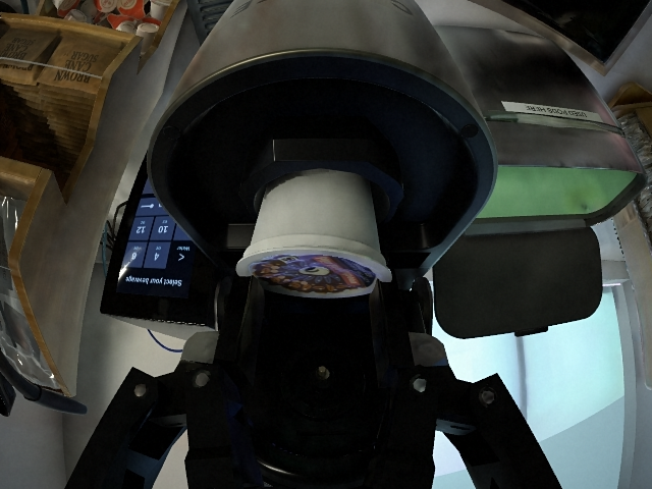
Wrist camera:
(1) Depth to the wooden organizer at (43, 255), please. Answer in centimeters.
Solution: around 11.2 cm
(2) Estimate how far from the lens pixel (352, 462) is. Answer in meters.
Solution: around 0.090 m
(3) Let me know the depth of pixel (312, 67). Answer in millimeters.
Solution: around 51 mm
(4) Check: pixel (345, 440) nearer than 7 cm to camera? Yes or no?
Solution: no
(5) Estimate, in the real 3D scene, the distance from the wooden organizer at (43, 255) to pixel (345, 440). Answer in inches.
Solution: around 7.3 in
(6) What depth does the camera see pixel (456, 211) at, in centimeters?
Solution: around 10.5 cm
